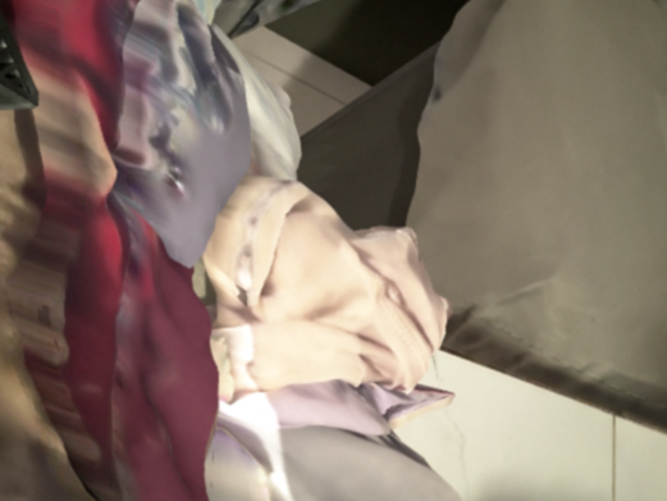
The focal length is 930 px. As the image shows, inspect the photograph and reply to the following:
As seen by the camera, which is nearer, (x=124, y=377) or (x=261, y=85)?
(x=124, y=377)

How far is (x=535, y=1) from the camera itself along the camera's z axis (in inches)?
48.90

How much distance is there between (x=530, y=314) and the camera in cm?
108.4

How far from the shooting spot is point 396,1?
2063 millimetres

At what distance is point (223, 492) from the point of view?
310mm

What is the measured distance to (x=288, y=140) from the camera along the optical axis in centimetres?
50.6

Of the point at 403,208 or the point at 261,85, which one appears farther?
the point at 403,208

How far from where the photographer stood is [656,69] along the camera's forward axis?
1272 mm

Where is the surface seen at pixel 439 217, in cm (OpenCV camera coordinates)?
(13.0, -4.1, 113.2)

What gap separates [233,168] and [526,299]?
80.9cm

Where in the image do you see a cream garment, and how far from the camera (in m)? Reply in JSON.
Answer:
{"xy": [298, 281], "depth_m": 0.339}

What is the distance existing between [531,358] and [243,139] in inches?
31.72

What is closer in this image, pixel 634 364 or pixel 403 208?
pixel 634 364

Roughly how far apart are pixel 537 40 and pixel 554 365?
43.2 cm

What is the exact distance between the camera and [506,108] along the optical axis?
1.16 m

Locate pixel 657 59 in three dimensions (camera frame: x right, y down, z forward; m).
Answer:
(0.452, -0.266, 1.287)

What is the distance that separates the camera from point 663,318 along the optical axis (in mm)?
1107

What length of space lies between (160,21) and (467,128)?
87.8 cm
